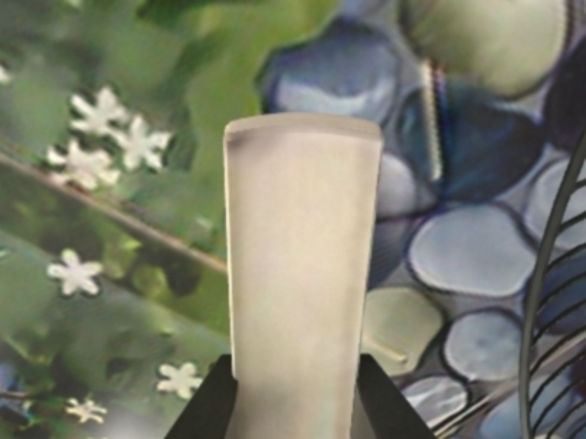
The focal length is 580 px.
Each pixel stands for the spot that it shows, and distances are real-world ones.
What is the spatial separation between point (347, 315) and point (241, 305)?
18 millimetres

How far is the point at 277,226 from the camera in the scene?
93mm

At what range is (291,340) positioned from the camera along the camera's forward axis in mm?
107

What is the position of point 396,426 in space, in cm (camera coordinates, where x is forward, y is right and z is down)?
(9.6, 1.7, 3.4)

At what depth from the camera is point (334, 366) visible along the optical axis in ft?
0.355

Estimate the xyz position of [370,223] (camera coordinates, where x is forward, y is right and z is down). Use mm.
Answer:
(90, 12, 1)

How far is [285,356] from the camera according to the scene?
0.109 m

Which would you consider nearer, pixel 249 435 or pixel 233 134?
pixel 233 134

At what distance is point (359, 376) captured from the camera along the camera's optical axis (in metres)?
0.109

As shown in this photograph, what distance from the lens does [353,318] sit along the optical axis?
0.101 meters

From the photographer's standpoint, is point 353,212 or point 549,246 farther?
point 549,246

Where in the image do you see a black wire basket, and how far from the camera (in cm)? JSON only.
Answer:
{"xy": [565, 190], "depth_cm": 13.6}

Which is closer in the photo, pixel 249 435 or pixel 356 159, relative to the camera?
pixel 356 159

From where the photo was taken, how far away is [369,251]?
93 millimetres

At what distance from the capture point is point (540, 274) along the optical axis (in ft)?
0.491

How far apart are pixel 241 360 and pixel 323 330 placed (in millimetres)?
16

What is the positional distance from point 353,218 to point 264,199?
14 mm
